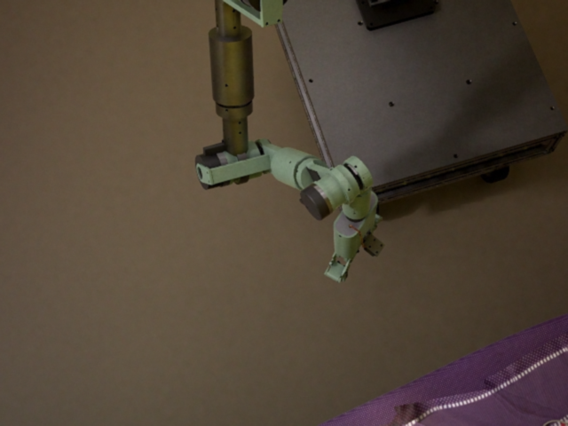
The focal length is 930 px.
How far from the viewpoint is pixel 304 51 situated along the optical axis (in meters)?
2.140

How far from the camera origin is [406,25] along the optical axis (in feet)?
7.094

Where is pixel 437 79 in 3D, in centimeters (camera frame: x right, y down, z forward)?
(35.2, -30.5, 211.5)

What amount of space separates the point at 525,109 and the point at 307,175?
0.787 m

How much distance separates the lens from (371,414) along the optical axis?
150.6cm

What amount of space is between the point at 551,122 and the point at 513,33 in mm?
239

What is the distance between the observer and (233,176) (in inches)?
64.72

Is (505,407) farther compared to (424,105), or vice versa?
(424,105)

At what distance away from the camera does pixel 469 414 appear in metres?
1.506

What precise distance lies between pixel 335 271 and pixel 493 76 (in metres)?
0.724

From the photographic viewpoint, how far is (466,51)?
2.139 meters

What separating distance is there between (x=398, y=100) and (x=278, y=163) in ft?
1.986

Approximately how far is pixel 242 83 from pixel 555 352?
690mm

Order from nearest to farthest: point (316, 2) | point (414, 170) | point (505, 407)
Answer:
point (505, 407) < point (414, 170) < point (316, 2)

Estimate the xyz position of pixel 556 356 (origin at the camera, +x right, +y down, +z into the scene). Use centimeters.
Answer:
(45.3, 23.8, 153.6)

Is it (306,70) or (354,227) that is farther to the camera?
(306,70)

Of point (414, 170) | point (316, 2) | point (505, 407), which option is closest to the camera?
point (505, 407)

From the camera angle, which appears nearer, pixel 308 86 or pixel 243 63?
pixel 243 63

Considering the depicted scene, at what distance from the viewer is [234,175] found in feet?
5.395

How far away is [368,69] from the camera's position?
6.969 feet

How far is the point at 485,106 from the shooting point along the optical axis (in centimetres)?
209.3

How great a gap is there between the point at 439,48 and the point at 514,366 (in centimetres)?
88.2

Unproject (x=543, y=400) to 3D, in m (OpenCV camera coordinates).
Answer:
(0.424, 0.307, 1.512)
